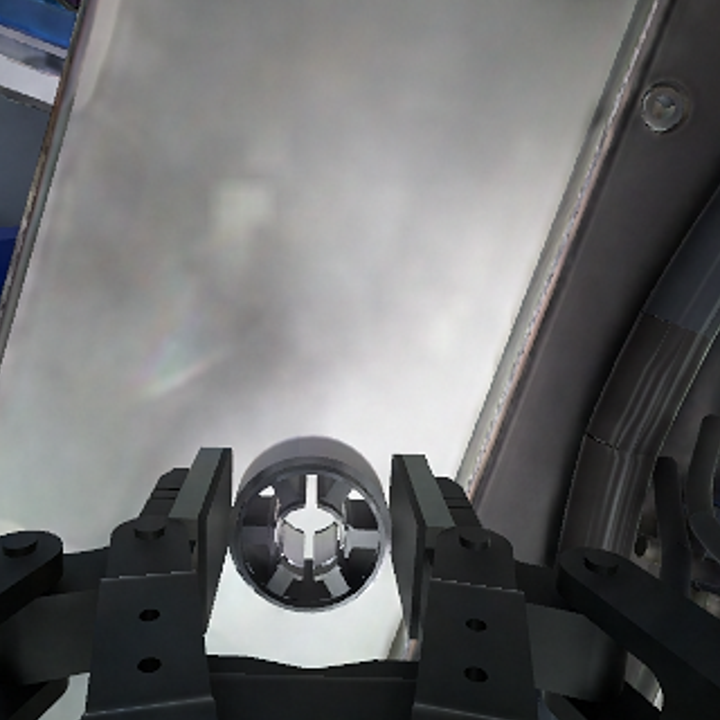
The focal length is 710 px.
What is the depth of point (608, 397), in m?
0.199
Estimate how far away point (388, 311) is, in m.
0.220
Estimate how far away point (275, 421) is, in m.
0.224
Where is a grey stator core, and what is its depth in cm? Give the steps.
Position in the image: (363, 523)
Endpoints: (309, 434), (309, 611)
Span in the image = 611 - 434 = 177 px
True span ≈ 3.8 cm
Distance = focal length × true span / span in the image = 710 × 3.8 / 177 = 15.2 cm
